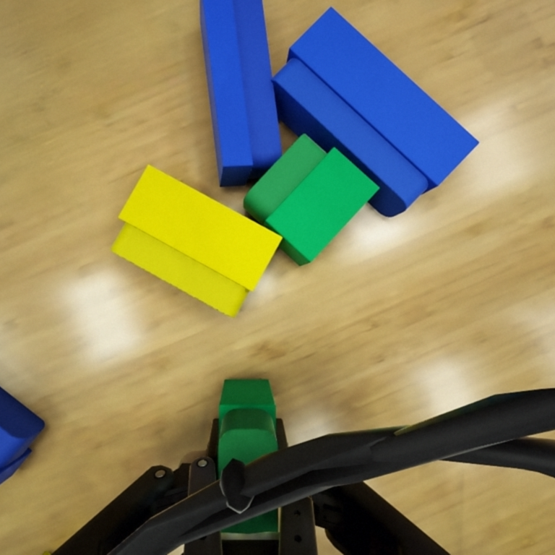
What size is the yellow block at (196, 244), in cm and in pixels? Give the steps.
Actual span ≈ 9.4 cm
Edge pixels: (124, 205), (259, 278)
Span in pixels = √((259 − 124)² + (278 − 205)²) = 153 px
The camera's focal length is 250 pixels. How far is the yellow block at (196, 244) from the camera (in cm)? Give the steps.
Distance from the camera = focal length × actual span ÷ span in pixels = 250 × 9.4 ÷ 153 = 15.4 cm
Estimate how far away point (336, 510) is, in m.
0.108
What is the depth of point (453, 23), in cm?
19.1
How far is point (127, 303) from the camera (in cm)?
18.5
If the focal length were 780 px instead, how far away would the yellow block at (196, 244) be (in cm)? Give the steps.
Distance from the camera = focal length × actual span ÷ span in pixels = 780 × 9.4 ÷ 153 = 47.9 cm
